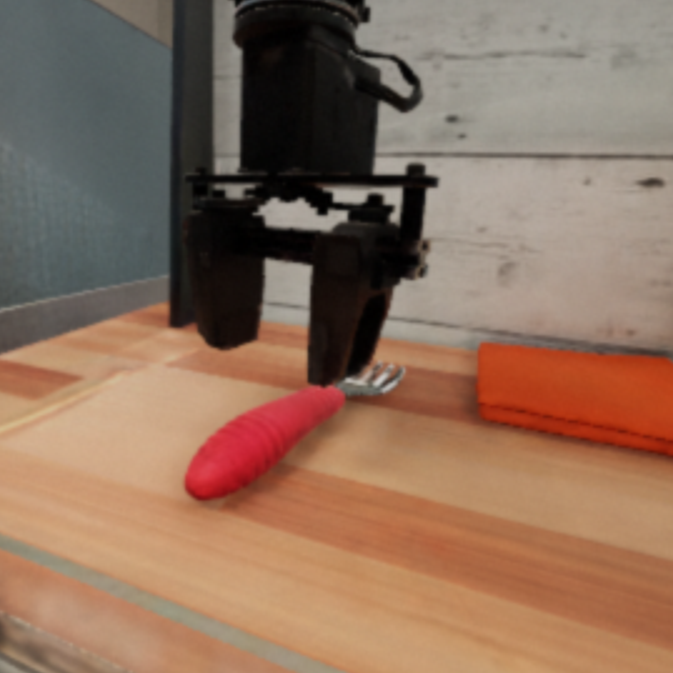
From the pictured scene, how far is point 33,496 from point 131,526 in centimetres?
3.5

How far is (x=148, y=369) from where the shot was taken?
8.84 inches

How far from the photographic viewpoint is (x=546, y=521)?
0.143 meters

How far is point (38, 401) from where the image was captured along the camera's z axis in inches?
7.12

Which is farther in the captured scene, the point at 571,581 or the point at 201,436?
the point at 201,436

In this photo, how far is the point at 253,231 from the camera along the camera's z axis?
0.149 meters

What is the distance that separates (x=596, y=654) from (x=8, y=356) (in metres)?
0.268

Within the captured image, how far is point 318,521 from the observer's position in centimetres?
13.2

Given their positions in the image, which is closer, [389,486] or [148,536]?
[148,536]

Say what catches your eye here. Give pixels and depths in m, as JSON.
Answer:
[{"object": "fork", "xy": [253, 434], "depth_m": 0.142}]

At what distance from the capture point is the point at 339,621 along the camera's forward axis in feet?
0.338

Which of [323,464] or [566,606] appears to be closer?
[566,606]

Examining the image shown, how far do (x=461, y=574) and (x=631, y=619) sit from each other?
0.117 ft

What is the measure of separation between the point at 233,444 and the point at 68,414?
0.087m

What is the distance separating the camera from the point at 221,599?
104mm

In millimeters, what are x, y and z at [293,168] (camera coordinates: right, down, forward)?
(-14, -51, 128)

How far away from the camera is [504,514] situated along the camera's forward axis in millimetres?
144

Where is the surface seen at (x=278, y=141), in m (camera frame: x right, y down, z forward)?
(-0.019, -0.061, 0.129)
